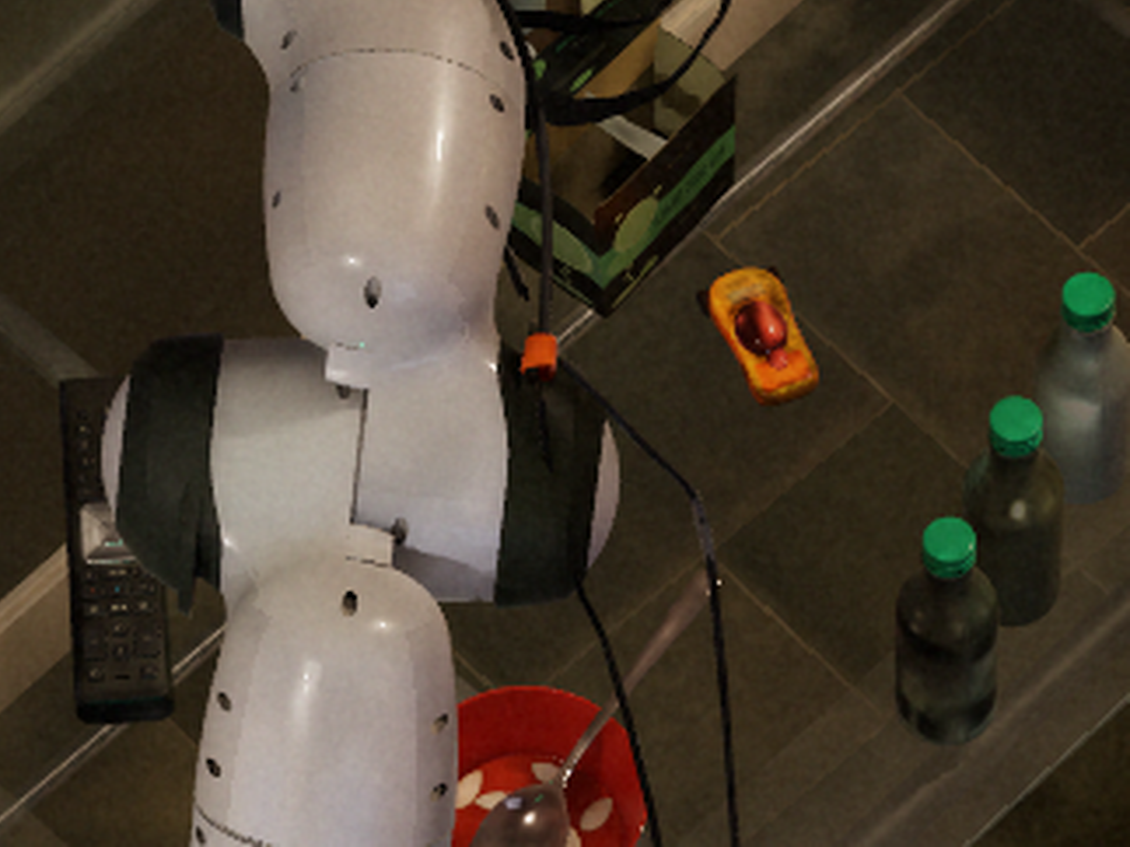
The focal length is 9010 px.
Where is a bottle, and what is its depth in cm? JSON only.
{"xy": [942, 673], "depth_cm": 431.7}
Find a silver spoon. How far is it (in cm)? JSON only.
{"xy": [537, 827], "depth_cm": 436.6}
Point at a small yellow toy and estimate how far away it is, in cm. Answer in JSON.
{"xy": [771, 376], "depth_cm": 447.7}
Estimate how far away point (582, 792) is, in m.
4.382
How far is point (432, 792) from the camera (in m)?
3.793
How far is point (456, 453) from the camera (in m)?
3.806
